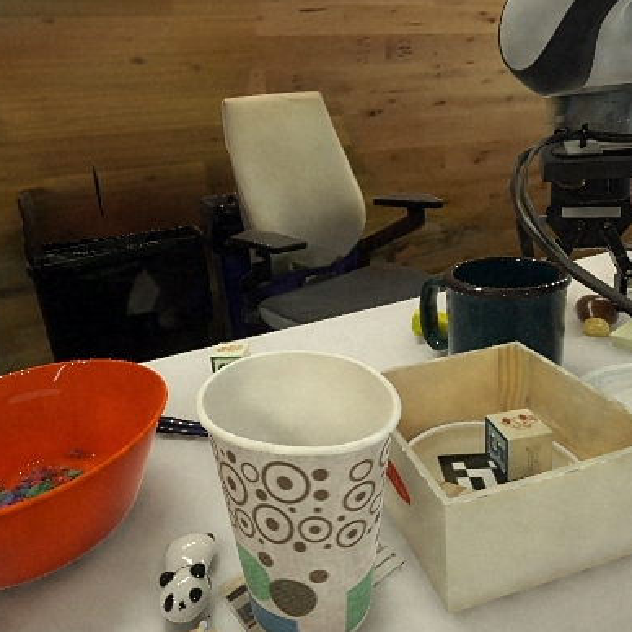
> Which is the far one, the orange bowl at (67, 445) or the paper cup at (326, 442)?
The orange bowl
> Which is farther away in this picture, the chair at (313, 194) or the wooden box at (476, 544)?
The chair
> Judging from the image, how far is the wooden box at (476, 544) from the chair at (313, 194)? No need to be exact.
~1.4 m
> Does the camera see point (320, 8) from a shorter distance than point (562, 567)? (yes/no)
No
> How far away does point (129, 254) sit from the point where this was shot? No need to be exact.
~1.7 m
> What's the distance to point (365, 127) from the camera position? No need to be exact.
~2.1 m
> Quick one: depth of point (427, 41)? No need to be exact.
~2.1 m
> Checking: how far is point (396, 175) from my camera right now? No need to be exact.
~2.2 m
